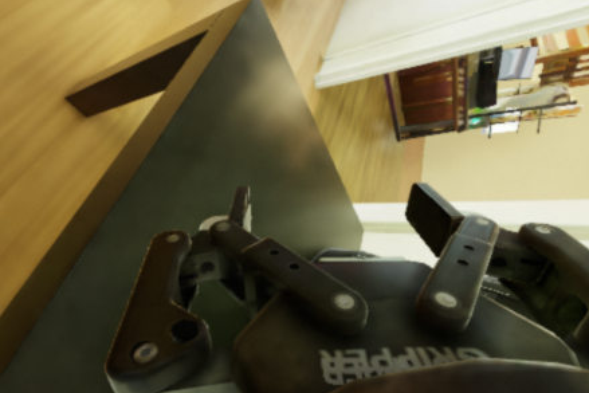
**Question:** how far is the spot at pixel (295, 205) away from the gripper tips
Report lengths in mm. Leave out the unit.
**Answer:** 248

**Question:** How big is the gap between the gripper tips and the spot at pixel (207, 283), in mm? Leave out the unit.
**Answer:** 158

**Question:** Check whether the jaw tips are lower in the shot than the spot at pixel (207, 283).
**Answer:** no

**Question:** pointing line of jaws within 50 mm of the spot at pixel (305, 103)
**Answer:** yes

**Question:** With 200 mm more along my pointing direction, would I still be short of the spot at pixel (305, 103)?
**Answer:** yes

